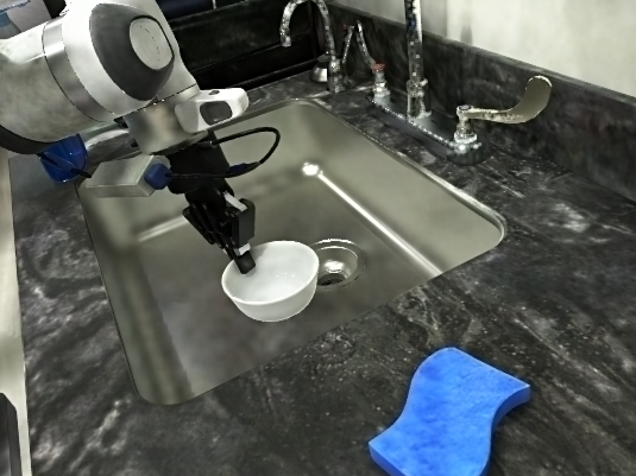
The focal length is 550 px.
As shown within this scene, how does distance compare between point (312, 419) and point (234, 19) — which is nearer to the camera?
point (312, 419)

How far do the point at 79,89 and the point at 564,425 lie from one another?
18.43 inches

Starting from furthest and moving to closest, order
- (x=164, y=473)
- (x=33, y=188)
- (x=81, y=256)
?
(x=33, y=188), (x=81, y=256), (x=164, y=473)

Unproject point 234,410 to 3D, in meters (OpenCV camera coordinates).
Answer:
(-0.065, 0.136, 0.439)

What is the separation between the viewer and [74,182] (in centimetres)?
82.8

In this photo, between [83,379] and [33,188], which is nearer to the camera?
[83,379]

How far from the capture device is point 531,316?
0.46 metres

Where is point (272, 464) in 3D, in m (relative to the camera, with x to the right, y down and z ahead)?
(-0.032, 0.162, 0.393)

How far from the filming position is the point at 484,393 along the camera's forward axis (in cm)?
38.4

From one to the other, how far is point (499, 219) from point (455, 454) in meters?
0.29

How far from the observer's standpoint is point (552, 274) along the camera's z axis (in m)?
0.49

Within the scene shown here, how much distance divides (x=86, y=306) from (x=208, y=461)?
254 mm

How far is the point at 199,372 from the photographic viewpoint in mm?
674

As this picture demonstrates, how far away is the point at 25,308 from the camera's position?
1.966 feet

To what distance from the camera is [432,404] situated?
1.262 feet

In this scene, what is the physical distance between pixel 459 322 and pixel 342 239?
1.308 feet

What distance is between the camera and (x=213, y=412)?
1.447ft
